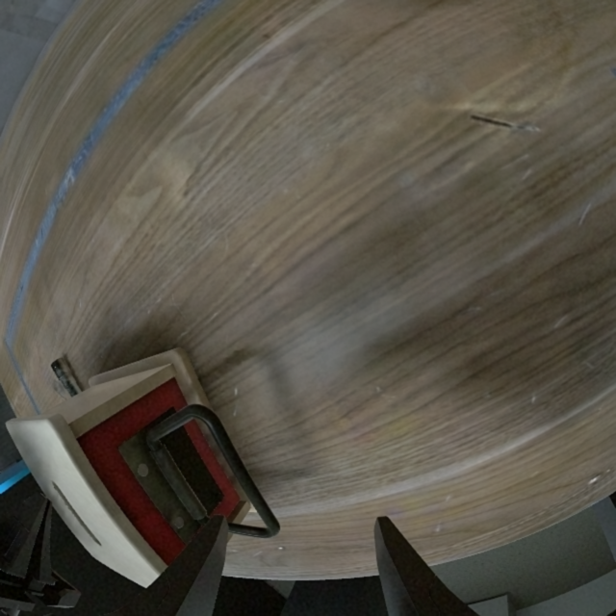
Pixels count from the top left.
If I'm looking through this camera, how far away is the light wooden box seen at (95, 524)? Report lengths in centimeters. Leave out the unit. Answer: 12.4
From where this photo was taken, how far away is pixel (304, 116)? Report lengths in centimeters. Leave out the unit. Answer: 14.5
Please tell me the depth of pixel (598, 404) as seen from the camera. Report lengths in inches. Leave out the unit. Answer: 4.9
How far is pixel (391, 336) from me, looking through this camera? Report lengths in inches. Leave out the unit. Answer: 6.3
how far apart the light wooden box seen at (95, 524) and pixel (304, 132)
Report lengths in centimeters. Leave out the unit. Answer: 25.7
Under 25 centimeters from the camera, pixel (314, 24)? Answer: Yes.
